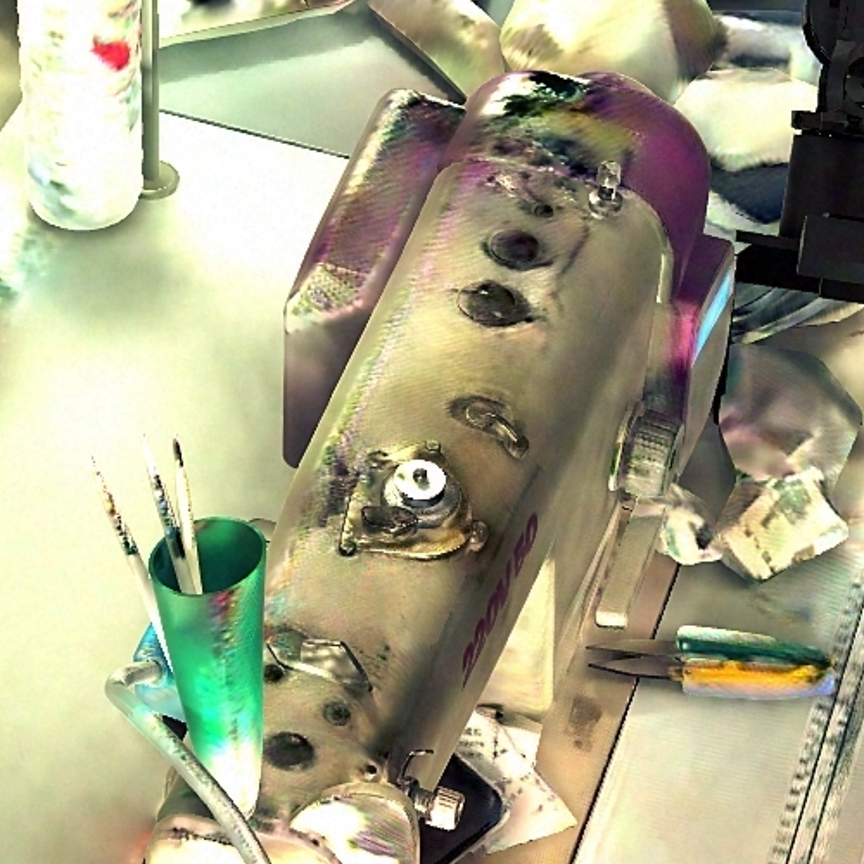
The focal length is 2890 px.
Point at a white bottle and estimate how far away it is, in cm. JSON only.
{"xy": [87, 9], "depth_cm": 148.2}
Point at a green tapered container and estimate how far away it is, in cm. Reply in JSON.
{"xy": [230, 738], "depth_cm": 98.1}
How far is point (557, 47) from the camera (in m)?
1.64
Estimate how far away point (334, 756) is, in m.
1.04
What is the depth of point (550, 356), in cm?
122.3
